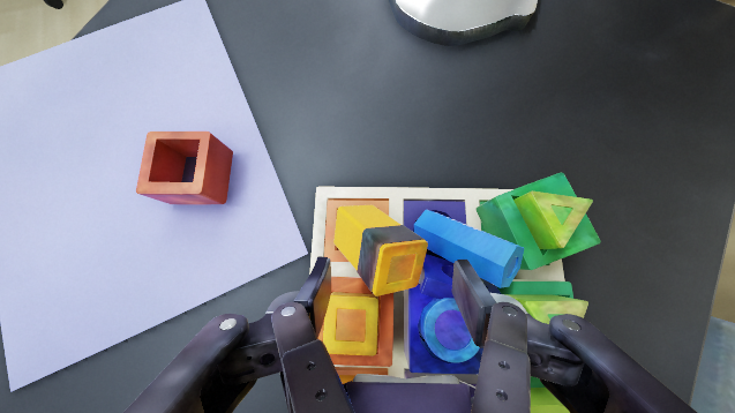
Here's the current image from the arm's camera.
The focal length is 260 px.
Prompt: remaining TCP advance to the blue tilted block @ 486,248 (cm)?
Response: 2.4 cm

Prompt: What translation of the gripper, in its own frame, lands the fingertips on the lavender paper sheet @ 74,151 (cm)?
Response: 30.9 cm left; 5.4 cm up; 12.9 cm forward

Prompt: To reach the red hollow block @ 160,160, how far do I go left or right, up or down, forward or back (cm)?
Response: 19.5 cm left; 4.9 cm up; 9.3 cm forward

